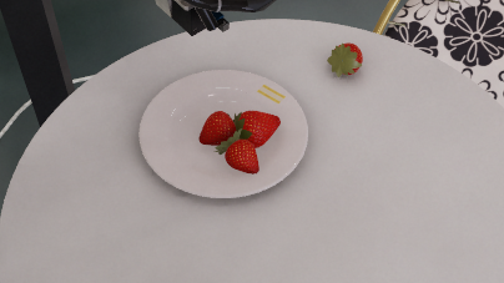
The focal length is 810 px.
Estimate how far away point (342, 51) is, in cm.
82.1
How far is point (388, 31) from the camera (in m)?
1.106
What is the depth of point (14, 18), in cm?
100.3
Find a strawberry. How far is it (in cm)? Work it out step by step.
Pixel: (238, 158)
Edge pixels: (227, 139), (253, 174)
Apparent size = sqrt((253 - 227)^2 + (174 - 139)^2) = 44 px
True size: about 3.9 cm
Depth = focal length * true size / apparent size = 810 * 3.9 / 44 = 71.8 cm
